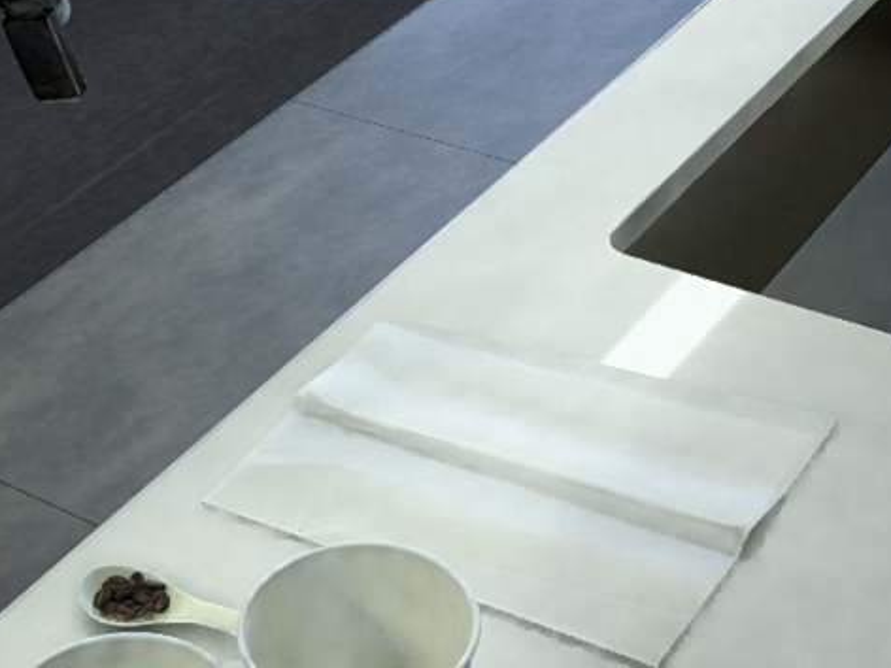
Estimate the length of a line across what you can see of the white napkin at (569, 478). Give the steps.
Real span: about 23.7 cm
Endpoints: (307, 383), (745, 542)
Span in pixels = sqrt((745 - 307)^2 + (542 - 383)^2) = 466 px
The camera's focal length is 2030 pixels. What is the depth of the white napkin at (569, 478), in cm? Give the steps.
Distance = focal length * real span / span in pixels = 2030 * 23.7 / 466 = 103.2 cm
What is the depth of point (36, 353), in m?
2.597
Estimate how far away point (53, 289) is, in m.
2.721
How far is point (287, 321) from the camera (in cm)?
261.0
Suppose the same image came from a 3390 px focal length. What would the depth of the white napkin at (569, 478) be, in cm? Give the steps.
Distance = focal length * real span / span in pixels = 3390 * 23.7 / 466 = 172.4 cm
